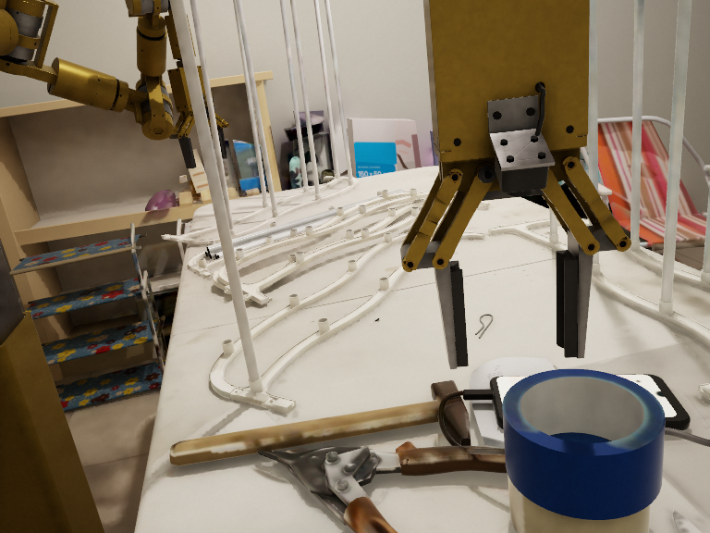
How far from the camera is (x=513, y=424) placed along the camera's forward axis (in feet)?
1.306

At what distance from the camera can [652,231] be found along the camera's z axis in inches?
83.68

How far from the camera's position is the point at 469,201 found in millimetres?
349

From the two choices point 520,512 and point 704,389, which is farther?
point 704,389

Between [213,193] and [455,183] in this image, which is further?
[213,193]

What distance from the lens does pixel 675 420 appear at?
509 millimetres

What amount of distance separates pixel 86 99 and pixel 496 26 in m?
1.258

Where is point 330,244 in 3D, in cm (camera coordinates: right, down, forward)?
(-4.6, -4.1, 112.3)

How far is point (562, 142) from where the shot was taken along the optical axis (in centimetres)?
33.1

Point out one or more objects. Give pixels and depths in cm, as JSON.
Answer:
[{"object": "outer pole", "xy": [221, 171], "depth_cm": 126.3}, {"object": "inner pole", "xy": [680, 95], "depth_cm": 61.5}, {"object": "blue tape roll", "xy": [586, 401], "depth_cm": 44.6}, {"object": "blue patterned rack", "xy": [119, 291], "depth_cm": 215.3}, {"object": "hammer", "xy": [202, 449], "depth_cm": 55.2}]

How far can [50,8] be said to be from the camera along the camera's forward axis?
1241 mm

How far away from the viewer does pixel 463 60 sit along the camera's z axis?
0.319 meters

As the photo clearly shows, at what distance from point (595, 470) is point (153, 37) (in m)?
1.310

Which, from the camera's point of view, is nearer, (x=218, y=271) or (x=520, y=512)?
(x=520, y=512)

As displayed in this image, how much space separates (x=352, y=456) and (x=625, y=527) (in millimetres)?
217

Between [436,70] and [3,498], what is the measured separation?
1018mm

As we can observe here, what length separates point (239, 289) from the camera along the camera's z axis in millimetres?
617

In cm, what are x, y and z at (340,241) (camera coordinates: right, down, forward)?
(-2.7, -4.9, 113.8)
